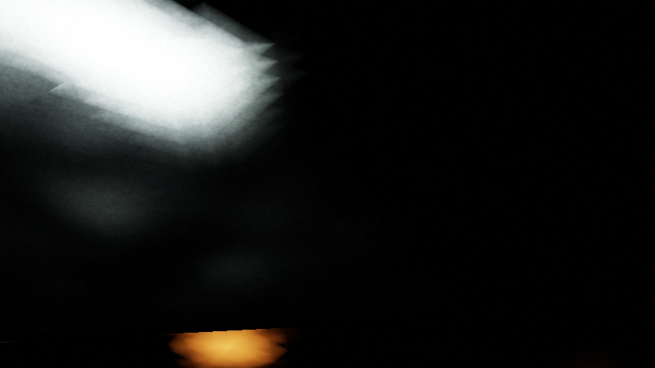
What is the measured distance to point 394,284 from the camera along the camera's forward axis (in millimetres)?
1208

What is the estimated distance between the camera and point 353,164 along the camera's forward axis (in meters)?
1.023

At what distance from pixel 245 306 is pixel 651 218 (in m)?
0.569

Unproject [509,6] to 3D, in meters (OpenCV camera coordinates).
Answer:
(0.180, -0.176, 0.851)

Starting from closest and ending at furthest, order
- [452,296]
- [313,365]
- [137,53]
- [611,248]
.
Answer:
[137,53] → [611,248] → [452,296] → [313,365]

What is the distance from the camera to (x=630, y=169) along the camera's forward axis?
3.379 ft

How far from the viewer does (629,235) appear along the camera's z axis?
112.6 cm

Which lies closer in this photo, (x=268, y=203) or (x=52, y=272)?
(x=268, y=203)

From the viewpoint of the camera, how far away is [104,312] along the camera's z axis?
49.53 inches

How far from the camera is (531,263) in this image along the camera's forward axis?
117.3cm

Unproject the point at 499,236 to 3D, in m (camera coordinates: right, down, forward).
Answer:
(0.226, 0.068, 1.127)

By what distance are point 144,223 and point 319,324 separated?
33.5 centimetres

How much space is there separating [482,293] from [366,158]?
32.9cm

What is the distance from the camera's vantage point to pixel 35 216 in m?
1.095

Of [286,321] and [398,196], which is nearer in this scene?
[398,196]

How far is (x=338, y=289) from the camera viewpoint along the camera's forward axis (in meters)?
1.217

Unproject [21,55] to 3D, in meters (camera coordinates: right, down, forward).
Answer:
(-0.316, -0.133, 0.899)

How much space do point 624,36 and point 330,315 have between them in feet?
1.968

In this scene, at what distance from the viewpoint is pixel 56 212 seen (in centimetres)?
109.0

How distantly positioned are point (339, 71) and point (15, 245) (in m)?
0.517

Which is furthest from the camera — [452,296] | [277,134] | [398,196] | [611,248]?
[452,296]

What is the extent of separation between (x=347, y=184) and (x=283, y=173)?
0.080 metres
